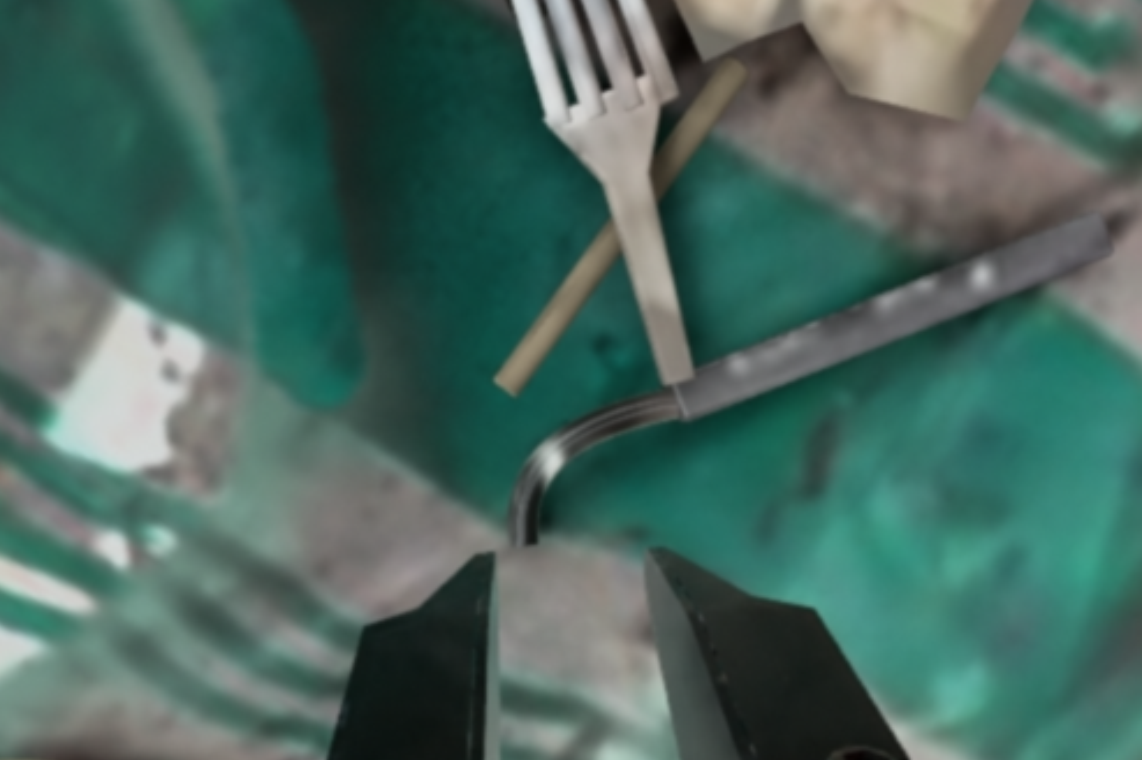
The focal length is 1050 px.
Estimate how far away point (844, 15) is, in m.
0.185
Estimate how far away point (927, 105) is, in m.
0.191
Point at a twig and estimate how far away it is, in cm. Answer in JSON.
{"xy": [575, 286], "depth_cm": 19.2}
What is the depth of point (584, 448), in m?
0.197
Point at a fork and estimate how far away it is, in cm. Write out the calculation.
Position in the image: (596, 121)
Endpoints: (558, 134), (678, 90)
Size in pixels = √((678 - 558)² + (134 - 90)²) = 128 px
Actual size ≈ 2.2 cm
Depth = focal length · actual size / size in pixels = 1050 · 2.2 / 128 = 18.0 cm
